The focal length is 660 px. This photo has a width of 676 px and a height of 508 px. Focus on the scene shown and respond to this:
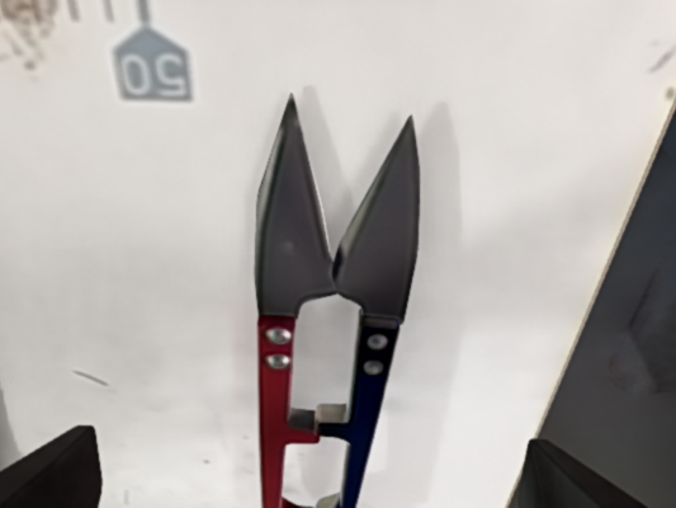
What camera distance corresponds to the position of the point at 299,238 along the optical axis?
0.12m

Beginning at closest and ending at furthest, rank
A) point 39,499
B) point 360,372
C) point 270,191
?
point 39,499 < point 270,191 < point 360,372

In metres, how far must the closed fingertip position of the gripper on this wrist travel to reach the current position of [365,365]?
0.02

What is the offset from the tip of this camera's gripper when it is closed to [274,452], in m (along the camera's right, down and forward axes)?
(-0.010, 0.009, 0.034)

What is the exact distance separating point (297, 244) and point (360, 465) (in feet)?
0.20

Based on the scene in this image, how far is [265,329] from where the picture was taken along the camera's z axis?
126 mm

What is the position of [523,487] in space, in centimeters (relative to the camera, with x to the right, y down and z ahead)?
(3.2, 4.0, 11.4)

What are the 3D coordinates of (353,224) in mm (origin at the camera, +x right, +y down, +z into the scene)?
(3, -5, 113)

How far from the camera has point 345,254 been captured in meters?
0.12

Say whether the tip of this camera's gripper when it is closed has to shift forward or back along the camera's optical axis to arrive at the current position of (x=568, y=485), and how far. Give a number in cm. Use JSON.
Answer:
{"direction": "back", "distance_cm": 1.9}

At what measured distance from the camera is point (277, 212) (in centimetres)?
11.3

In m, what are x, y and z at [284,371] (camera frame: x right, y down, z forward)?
(-0.011, 0.024, 0.132)

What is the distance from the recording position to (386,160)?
0.11m

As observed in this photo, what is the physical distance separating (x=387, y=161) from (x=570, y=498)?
0.06 m

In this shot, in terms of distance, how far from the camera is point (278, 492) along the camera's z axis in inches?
6.15

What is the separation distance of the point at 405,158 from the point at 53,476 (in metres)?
0.07

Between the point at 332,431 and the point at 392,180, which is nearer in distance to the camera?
the point at 392,180

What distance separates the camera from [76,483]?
101 mm

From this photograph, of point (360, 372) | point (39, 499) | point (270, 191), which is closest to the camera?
point (39, 499)

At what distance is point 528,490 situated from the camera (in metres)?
0.11

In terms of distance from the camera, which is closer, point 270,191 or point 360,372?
point 270,191

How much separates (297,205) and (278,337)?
28 millimetres

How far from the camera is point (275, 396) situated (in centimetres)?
13.7

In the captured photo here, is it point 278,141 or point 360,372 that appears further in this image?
point 360,372

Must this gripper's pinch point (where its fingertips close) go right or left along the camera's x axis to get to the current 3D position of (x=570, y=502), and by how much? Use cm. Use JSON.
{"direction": "right", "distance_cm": 3.7}
